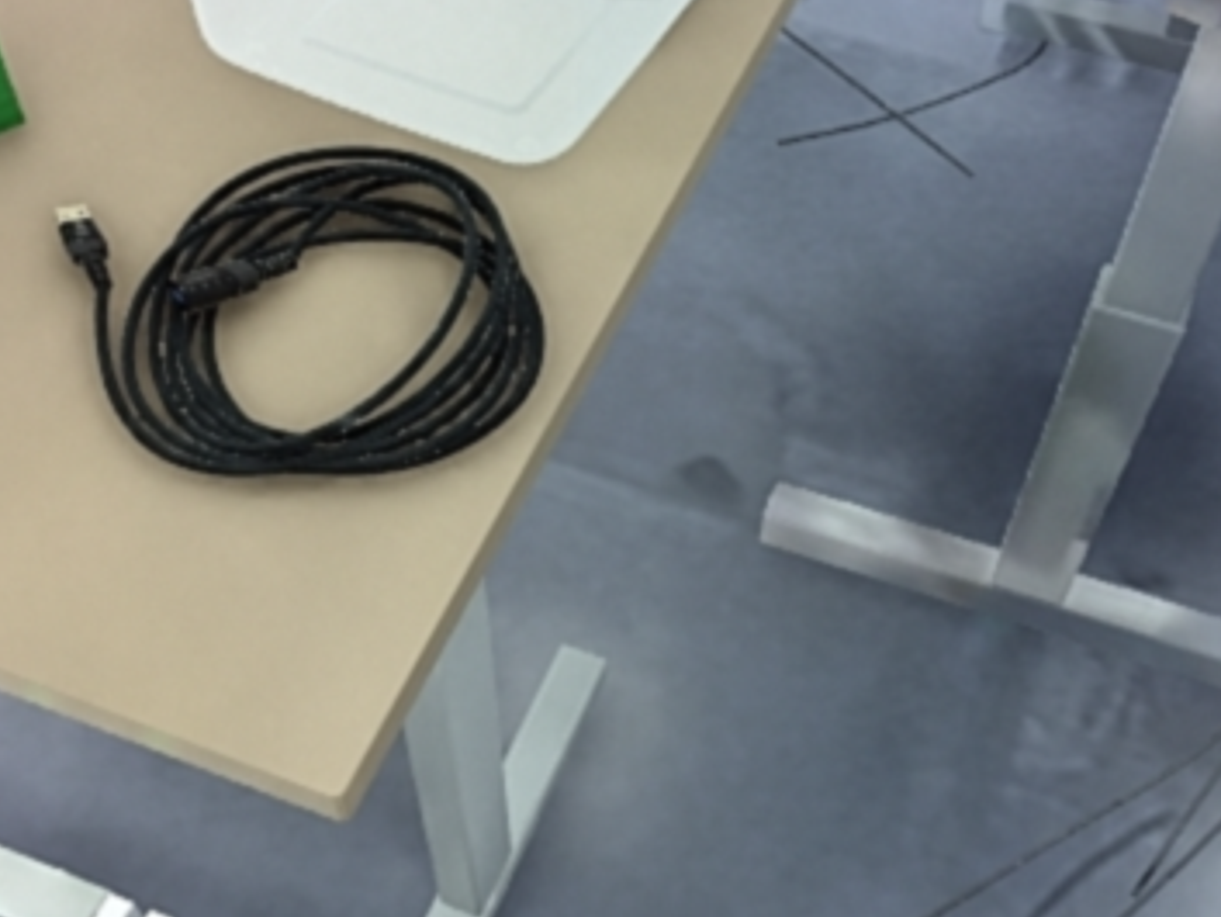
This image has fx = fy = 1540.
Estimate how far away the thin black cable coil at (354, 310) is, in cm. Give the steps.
Actual span ≈ 15.8 cm
Edge pixels: (100, 370), (521, 271)
Apparent span = √((521 − 100)² + (370 − 271)²) = 432 px
Distance from the camera = focal length × actual span / apparent span = 1540 × 15.8 / 432 = 56.3 cm
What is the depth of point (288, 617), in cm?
50.9
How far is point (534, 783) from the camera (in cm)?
139.7
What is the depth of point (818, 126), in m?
1.952
